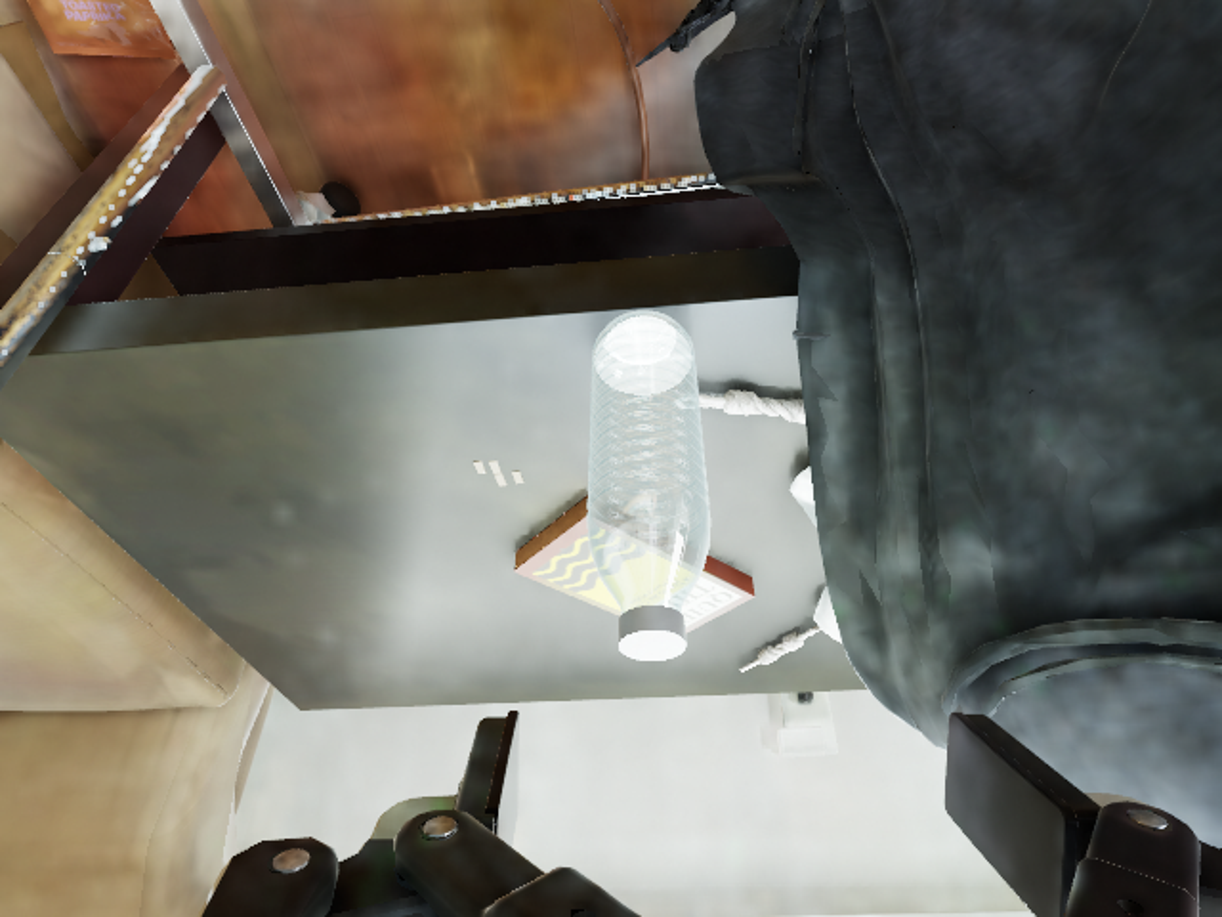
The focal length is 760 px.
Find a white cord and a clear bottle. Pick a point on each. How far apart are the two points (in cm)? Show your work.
White cord: at (753, 407), depth ≈ 48.2 cm
Clear bottle: at (625, 491), depth ≈ 35.0 cm
Offset across the image ≈ 9.7 cm
Depth offset = 48.2 - 35.0 = 13.2 cm
Total distance = √(offset across the image² + depth offset²) = √(9.7² + 13.2²) = 16.4 cm
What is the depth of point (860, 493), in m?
0.375
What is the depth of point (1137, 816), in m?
0.107
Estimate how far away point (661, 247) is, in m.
0.677
